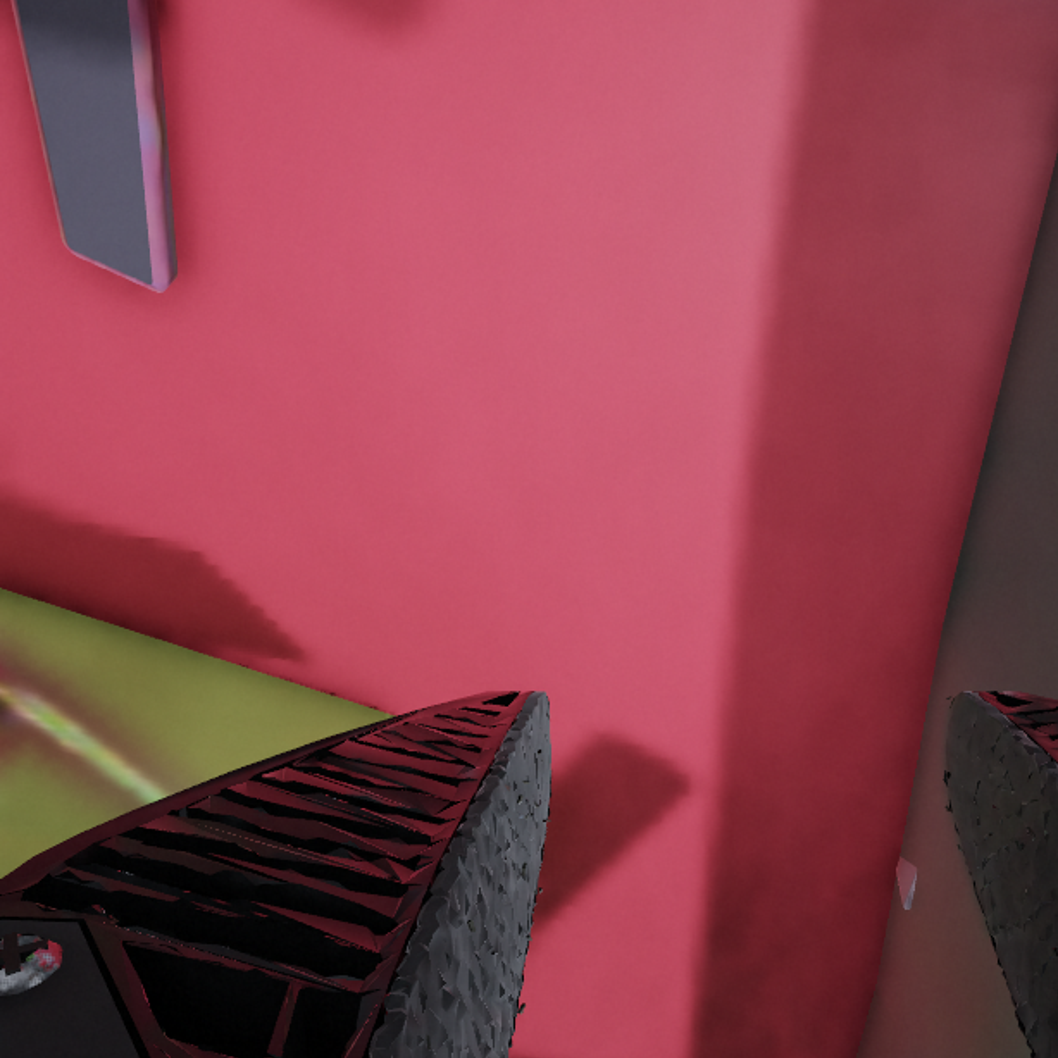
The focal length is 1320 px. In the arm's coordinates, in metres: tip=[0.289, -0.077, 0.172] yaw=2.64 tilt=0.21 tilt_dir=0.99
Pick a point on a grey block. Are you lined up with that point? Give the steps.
Grey block: at (78, 50)
Spot straight below the gripper: (714, 196)
Gap right in the picture ≈ -0.119 m
Gap up in the picture ≈ 0.030 m
Picture right, in the arm's axes = (cos(yaw), sin(yaw)) = (cos(2.64), sin(2.64)) = (-0.877, 0.481)
Picture up, in the arm's axes = (-sin(yaw), cos(yaw)) = (-0.481, -0.877)
Move = gap right * picture right + gap up * picture up = -0.119 * (-0.877, 0.481) + 0.030 * (-0.481, -0.877) = (0.090, -0.084) m
Target = tip + move = (0.289, -0.077) + (0.090, -0.084) = (0.379, -0.161) m
Length of the move = sqrt(0.090^2 + (-0.084)^2) = 0.123 m
Lined up (within 0.02 m)? 0.123 >= 0.02, so no
